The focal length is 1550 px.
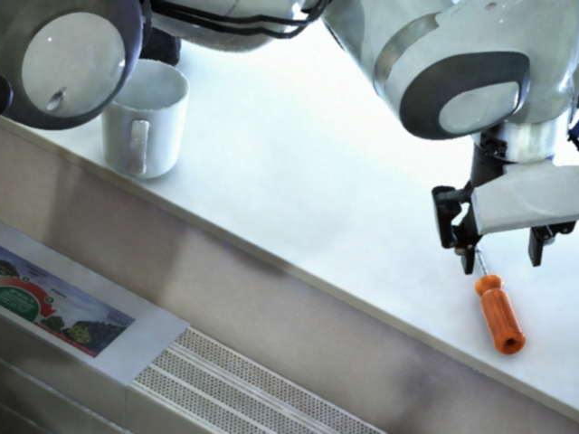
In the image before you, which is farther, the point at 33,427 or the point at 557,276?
the point at 33,427

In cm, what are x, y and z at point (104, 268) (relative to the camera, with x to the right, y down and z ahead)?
(-21.0, 5.9, 175.3)

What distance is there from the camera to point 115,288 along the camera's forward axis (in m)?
1.745

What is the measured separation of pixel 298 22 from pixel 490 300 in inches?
20.55

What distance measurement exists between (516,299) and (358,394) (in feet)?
0.657

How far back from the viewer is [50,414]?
5.712 ft

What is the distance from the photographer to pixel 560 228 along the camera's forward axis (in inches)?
56.42

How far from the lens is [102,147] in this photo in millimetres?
1630

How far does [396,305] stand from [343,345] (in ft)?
0.325

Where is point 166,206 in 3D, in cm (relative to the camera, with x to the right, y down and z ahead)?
(-12.9, -1.1, 162.2)

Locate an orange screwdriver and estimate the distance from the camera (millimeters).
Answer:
(499, 331), 1484 millimeters

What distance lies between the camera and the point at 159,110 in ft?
5.128

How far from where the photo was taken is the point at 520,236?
1637 mm

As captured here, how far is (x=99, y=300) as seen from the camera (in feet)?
5.666

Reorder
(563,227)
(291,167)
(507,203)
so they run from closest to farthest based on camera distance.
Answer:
(507,203) < (563,227) < (291,167)

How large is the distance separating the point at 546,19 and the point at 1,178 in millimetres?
780

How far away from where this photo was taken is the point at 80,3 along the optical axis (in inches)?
36.06

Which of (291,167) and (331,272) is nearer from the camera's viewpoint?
(331,272)
